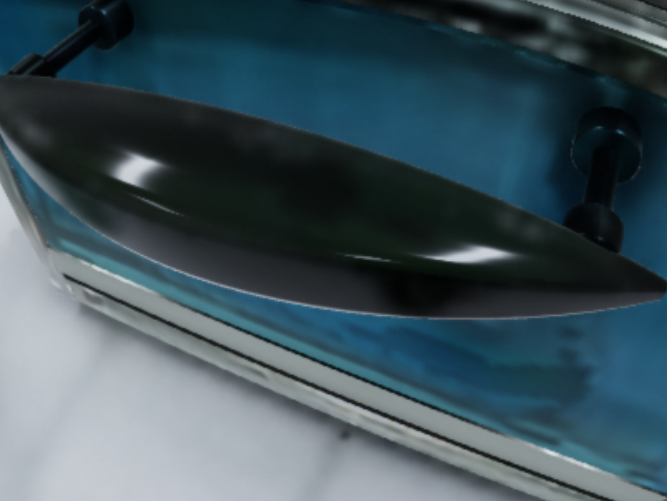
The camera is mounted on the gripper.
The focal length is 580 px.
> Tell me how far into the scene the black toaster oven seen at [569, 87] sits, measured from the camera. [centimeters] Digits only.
10.1
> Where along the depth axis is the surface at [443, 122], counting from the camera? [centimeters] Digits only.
12.0
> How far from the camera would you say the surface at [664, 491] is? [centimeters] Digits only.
17.6
